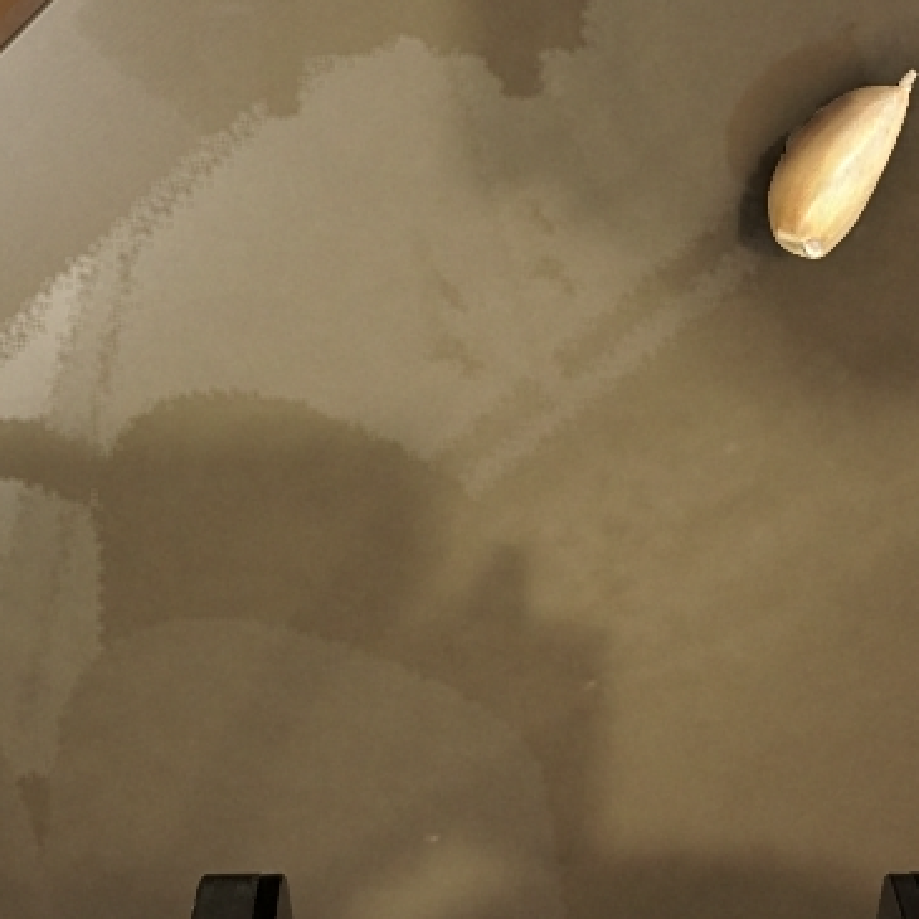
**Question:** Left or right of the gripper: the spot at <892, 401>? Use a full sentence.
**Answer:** For alignment with the spot at <892, 401>, the direction of travel is right.

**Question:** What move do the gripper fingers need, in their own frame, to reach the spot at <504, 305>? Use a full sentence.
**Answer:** Seen from the gripper's frame, the fingertips reach the spot at <504, 305> by moving 0.007 m to the left, 0.000 m up and 0.127 m forward.

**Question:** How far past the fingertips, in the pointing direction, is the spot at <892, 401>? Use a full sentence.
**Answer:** Moving straight along its axis, the tool tip reaches the level of the spot at <892, 401> after 0.135 m.

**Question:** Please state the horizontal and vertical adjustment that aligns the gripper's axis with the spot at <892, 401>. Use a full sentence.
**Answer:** To line the gripper up with the spot at <892, 401> in its own frame, it should move 0.061 m to the right and 0.022 m down.

